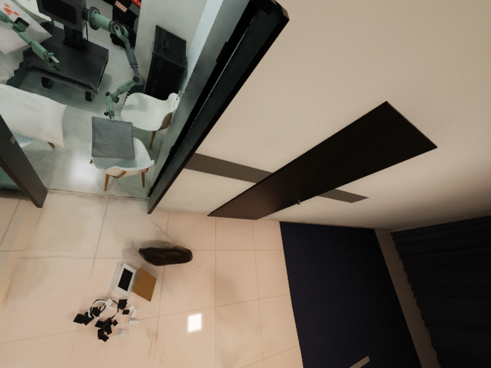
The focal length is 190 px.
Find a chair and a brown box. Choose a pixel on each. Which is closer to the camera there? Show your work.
Chair: pixel (153, 110), depth: about 217.7 cm
Brown box: pixel (146, 283), depth: about 175.9 cm
Comparison: 175.9 < 217.7
Closer: brown box
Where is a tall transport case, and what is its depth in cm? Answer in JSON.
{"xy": [166, 76], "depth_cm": 218.0}
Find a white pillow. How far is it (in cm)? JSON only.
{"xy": [47, 114], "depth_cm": 147.7}
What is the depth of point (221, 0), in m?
1.541
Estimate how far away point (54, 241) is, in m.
1.639
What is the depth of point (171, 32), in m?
2.221
